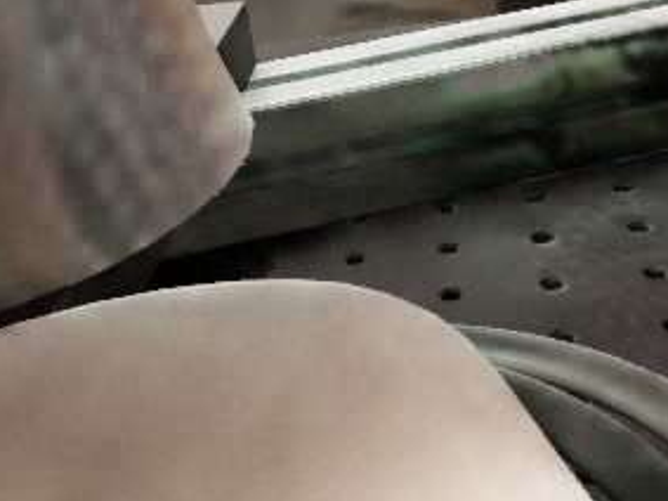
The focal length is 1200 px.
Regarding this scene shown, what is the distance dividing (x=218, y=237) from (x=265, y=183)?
0.021 m

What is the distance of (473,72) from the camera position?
0.333 meters

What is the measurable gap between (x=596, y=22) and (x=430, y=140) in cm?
5.8

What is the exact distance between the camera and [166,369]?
0.398 feet

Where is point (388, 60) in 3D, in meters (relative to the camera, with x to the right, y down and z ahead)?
(0.016, -0.055, 0.352)

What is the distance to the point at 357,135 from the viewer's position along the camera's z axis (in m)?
0.335

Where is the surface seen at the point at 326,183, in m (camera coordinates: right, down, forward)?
(-0.002, -0.019, 0.339)

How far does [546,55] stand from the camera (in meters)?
0.334

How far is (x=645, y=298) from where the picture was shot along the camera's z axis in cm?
28.3

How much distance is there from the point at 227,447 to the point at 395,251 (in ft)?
0.727

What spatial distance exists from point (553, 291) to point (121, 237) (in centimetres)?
12.3

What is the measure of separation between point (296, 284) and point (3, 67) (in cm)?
7.7

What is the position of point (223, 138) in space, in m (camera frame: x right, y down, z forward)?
(-0.022, -0.022, 0.237)

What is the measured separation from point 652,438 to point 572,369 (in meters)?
0.080

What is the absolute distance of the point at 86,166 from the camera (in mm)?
207

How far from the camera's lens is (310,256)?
1.083 ft

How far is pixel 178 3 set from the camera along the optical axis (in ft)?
0.766

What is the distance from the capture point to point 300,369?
0.389ft
